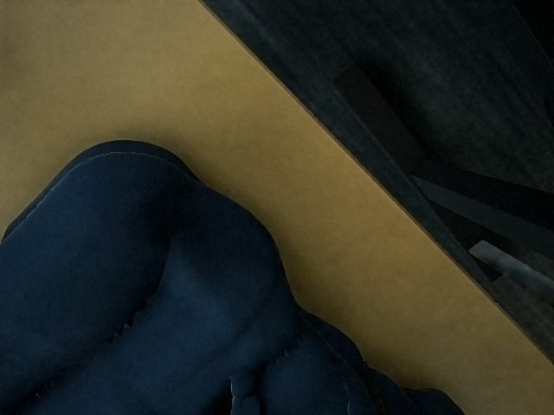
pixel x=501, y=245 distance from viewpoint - 96cm.
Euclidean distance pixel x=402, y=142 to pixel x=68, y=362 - 84cm.
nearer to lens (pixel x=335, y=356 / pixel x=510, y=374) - Pixel x=335, y=356.
